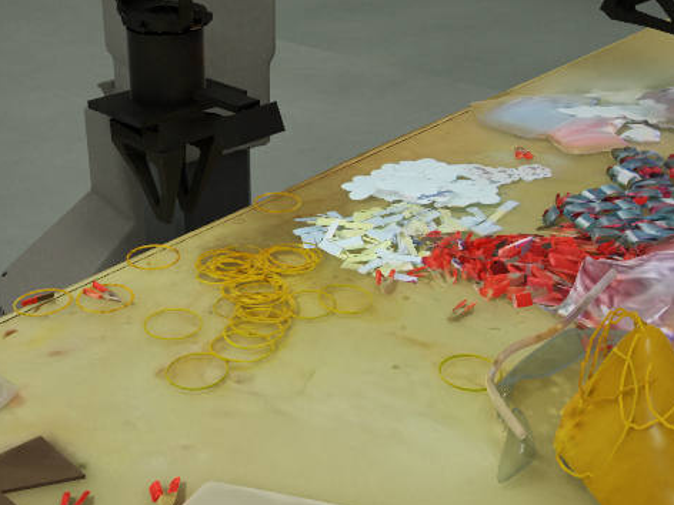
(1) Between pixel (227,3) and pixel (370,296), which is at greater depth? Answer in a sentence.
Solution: That would be pixel (227,3).
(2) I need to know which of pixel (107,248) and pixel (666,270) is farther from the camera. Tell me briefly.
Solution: Looks like pixel (107,248).
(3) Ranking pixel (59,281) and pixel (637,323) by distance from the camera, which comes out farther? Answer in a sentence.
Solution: It's pixel (59,281).
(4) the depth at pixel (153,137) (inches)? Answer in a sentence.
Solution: It's 28.8 inches away.
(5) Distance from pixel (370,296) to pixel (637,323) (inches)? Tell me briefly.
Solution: Just about 10.5 inches.
